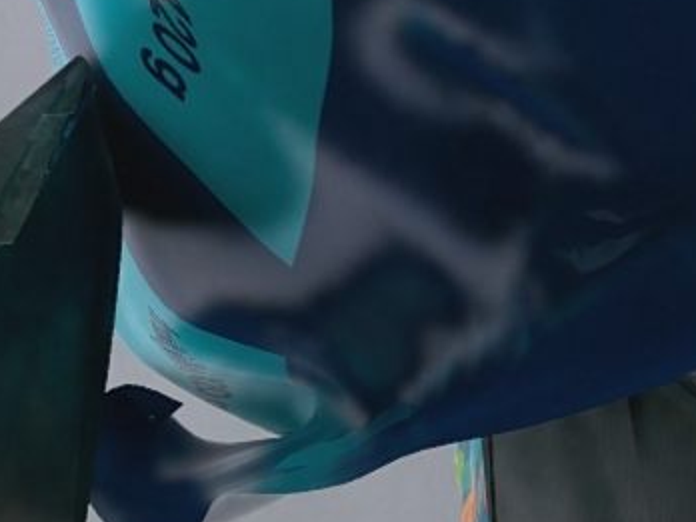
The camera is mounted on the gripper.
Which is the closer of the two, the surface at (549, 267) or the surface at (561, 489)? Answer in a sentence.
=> The surface at (549, 267) is closer to the camera.
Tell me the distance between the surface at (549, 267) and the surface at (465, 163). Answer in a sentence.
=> My estimate is 12 mm.
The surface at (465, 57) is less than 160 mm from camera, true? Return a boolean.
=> True
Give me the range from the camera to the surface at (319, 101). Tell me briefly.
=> Maybe 95 mm.
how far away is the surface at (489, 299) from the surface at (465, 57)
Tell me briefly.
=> 25 mm
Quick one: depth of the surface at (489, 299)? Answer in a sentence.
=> It's 96 mm away.
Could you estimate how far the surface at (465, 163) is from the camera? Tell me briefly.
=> Estimated at 90 mm.
